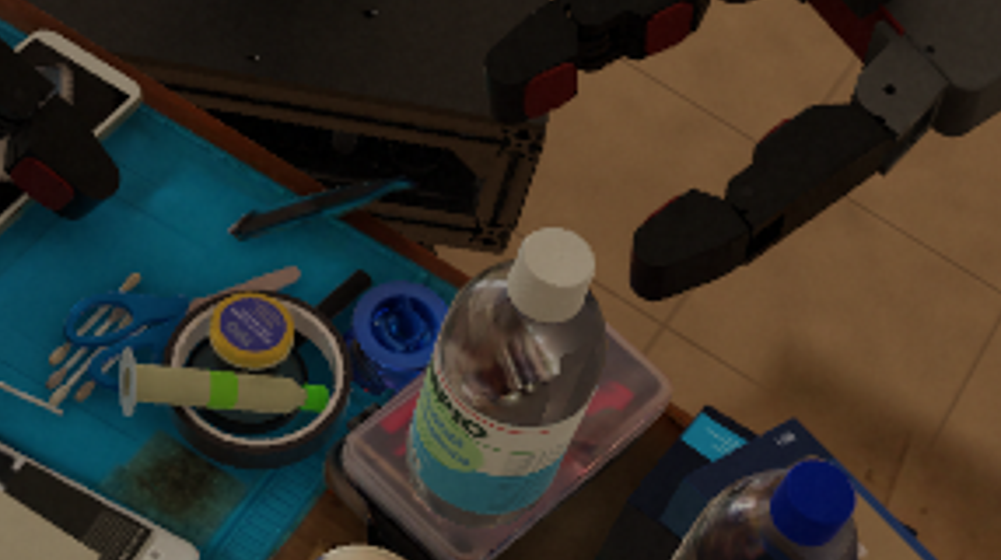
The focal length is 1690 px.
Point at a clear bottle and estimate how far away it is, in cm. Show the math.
Position in the image: (502, 376)
Endpoints: (427, 368), (577, 429)
Span in the image = sqrt((577 - 427)^2 + (429 - 368)^2) = 162 px
Real span ≈ 7.1 cm
Distance from the camera = focal length * real span / span in the image = 1690 * 7.1 / 162 = 74.1 cm
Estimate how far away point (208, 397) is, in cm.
82.2
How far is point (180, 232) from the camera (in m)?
0.909
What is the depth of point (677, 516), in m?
0.803
